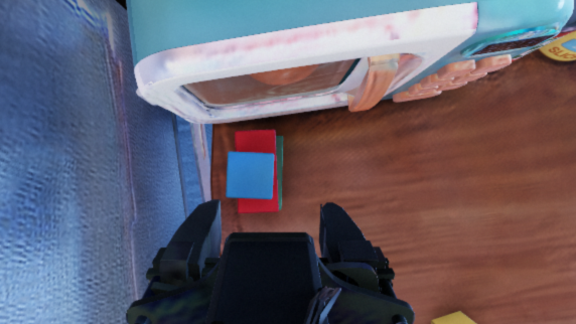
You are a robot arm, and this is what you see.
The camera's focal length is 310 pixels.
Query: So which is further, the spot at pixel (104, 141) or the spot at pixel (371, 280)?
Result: spot at pixel (104, 141)
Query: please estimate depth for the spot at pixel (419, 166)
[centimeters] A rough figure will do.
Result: 29
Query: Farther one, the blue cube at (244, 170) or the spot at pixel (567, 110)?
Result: spot at pixel (567, 110)
